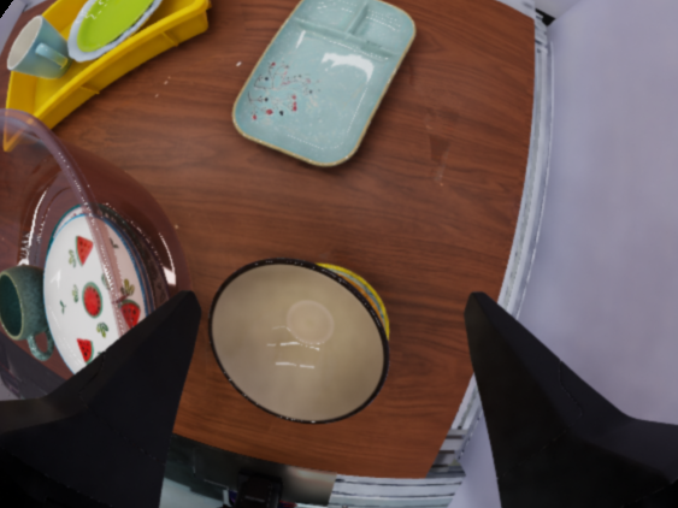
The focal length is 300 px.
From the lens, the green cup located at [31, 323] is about 0.230 m away.
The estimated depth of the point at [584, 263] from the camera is 0.243 m.
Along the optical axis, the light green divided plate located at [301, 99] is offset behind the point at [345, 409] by 0.082 m.
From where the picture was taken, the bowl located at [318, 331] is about 0.235 m away.
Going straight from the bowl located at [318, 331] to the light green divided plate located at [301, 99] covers 0.227 m.
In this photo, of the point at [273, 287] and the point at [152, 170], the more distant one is the point at [152, 170].
